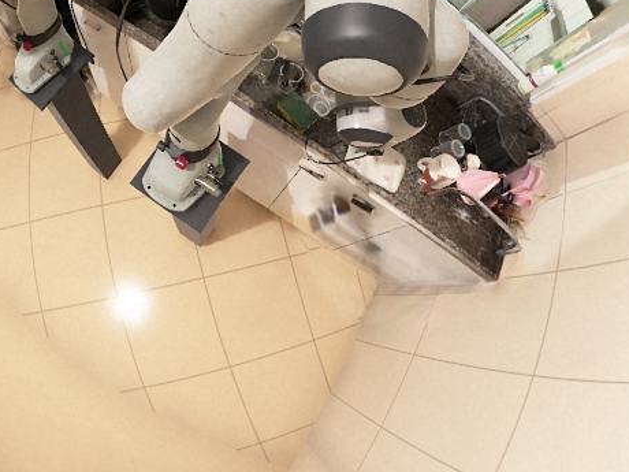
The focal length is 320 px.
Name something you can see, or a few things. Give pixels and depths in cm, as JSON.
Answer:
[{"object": "green sponge", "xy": [296, 114], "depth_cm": 85.2}]

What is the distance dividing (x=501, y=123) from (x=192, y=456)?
2020 millimetres

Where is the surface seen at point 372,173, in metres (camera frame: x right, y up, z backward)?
(0.173, 0.188, -0.923)

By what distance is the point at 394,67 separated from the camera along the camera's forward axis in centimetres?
19.8

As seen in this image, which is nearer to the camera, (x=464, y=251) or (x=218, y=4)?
(x=218, y=4)

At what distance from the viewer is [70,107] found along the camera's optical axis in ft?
2.61

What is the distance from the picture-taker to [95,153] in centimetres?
113.2

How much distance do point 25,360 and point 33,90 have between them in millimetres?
1348

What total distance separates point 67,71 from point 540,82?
155.5cm

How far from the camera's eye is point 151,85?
35.2 centimetres

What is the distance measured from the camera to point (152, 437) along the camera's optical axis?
4.104ft

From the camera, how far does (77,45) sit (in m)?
0.67

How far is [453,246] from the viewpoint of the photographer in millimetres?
971

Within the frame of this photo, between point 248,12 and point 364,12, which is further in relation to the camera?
point 248,12

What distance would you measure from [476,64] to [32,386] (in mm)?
2494

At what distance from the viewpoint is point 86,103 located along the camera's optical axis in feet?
2.85

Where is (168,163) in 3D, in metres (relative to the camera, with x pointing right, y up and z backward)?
(-0.321, 0.152, -0.633)

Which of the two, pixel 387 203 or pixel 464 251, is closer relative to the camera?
pixel 387 203
